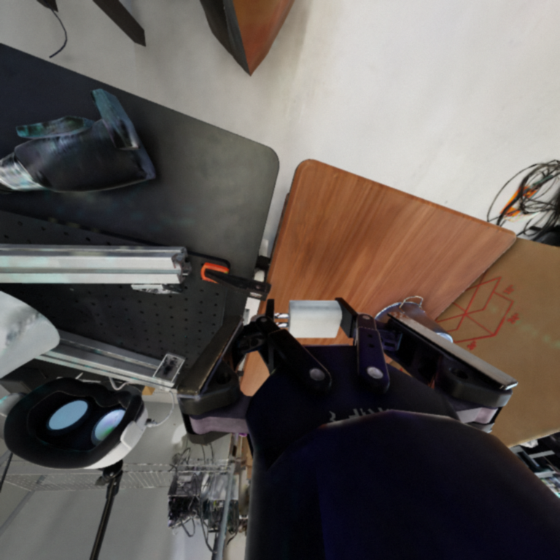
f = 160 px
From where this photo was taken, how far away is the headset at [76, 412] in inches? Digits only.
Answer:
12.3
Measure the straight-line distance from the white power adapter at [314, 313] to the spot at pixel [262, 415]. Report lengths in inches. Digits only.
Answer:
3.8
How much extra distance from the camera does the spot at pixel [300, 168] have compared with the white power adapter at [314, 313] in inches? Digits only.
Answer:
1.6
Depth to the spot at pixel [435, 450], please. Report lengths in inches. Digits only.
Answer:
1.2
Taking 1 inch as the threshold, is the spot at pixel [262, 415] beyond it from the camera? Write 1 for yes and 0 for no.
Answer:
1
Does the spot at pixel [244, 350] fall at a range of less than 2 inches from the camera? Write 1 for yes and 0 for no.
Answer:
0
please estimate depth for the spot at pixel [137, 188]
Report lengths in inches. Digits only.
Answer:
8.1
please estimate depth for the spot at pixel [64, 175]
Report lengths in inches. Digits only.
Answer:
6.7
